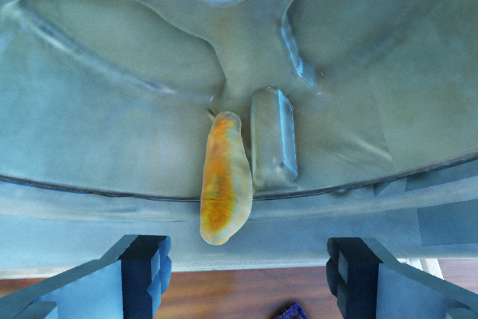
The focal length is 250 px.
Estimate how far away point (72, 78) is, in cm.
15.5
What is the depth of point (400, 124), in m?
0.138
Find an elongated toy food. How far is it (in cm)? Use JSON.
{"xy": [219, 217], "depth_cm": 14.2}
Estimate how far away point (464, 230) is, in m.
0.119
